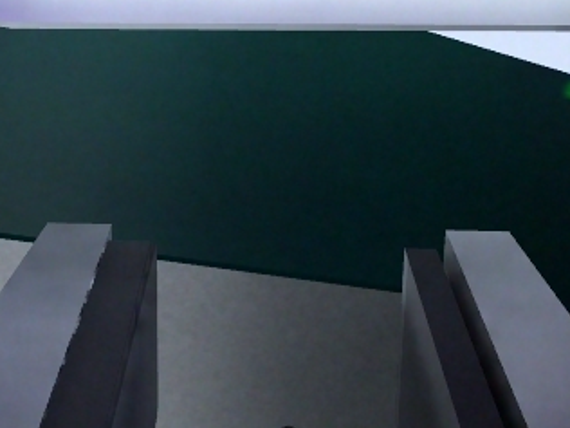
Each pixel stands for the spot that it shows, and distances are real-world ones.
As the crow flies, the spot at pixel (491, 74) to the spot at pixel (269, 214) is 7.5 centimeters.
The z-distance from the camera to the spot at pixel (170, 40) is 34.2 centimeters.
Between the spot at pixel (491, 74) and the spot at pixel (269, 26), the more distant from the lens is the spot at pixel (491, 74).
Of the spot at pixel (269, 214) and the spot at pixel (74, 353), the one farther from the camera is the spot at pixel (269, 214).
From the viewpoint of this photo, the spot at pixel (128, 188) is 35.7 centimeters away.
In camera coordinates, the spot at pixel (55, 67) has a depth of 34.5 centimeters.
